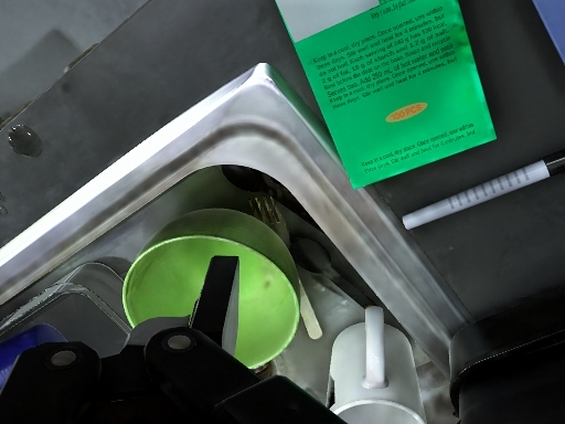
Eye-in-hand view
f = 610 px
distance from camera to the black spoon near (312, 257) (centimeters)? Write numbers in words.
=> fifty-six centimetres
Of the spot at pixel (216, 214) and the black dish rack near (475, 345), which sits deeper in the scene?
=> the spot at pixel (216, 214)
Give me the range from the camera to the white marker near (513, 179). Use centimeters. Write numbers in words.
=> thirty-five centimetres
Compare the spot at pixel (129, 377) with the fork near (278, 230): which one is closer to the camera?
=> the spot at pixel (129, 377)
